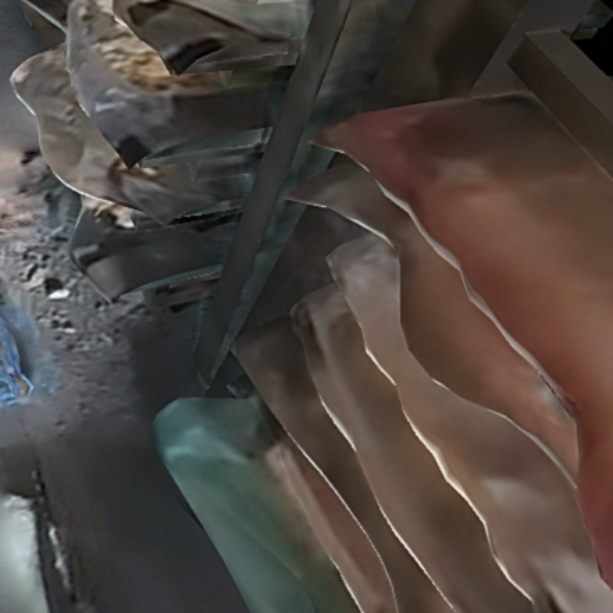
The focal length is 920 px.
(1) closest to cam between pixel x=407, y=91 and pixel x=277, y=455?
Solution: pixel x=407, y=91
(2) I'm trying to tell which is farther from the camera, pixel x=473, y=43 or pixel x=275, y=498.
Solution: pixel x=275, y=498
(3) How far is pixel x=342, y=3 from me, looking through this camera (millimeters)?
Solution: 676 mm
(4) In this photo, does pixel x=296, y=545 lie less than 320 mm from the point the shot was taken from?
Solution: no
